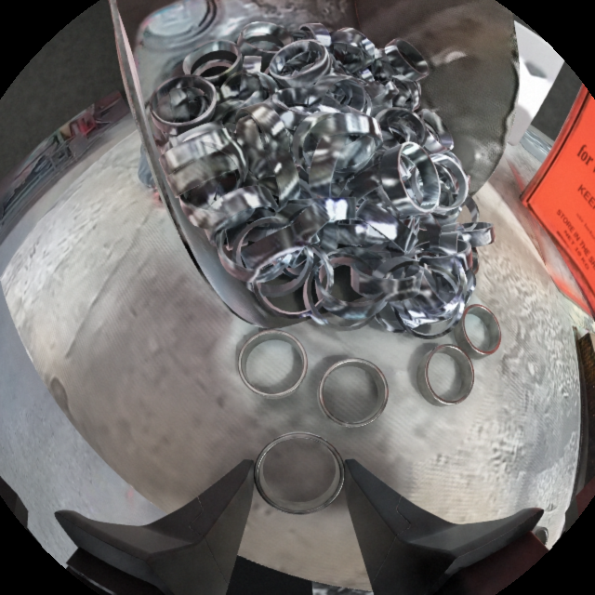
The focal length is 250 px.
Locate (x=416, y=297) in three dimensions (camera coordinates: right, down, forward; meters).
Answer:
(0.069, 0.000, 0.131)

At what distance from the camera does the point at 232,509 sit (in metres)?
0.057

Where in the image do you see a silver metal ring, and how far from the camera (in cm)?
(312, 505), 7.8 cm

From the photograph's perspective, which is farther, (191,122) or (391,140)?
(391,140)

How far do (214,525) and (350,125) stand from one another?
0.171 meters

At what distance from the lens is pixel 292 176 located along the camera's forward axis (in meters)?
0.123

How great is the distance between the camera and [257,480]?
8.1 cm

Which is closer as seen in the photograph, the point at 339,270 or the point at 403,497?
the point at 403,497

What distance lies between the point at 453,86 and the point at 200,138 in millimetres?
223

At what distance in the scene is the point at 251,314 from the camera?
12.2 centimetres

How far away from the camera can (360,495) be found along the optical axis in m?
0.063

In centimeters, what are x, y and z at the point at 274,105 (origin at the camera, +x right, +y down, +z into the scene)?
(-1.4, -11.5, 11.6)

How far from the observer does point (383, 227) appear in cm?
13.2

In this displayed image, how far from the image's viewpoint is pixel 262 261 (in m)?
0.120

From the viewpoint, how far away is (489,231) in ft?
0.462

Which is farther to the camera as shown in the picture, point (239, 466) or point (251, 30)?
point (251, 30)

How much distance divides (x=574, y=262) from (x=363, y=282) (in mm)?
323

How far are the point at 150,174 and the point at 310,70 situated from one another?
0.196m
